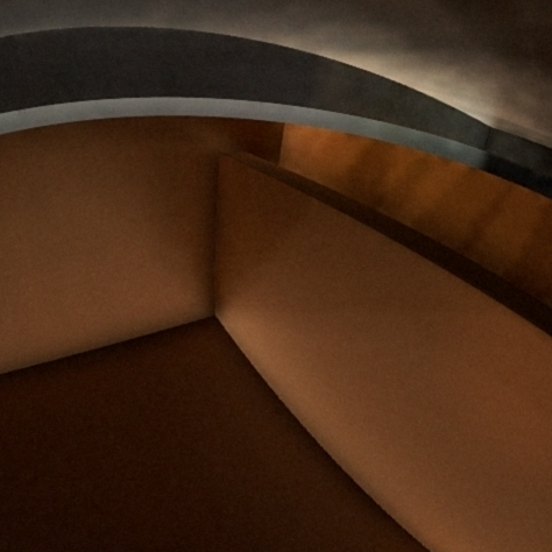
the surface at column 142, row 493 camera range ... 0.08 metres.
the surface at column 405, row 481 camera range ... 0.07 metres.
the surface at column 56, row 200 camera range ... 0.09 metres.
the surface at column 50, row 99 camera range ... 0.10 metres.
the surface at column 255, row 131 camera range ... 0.12 metres.
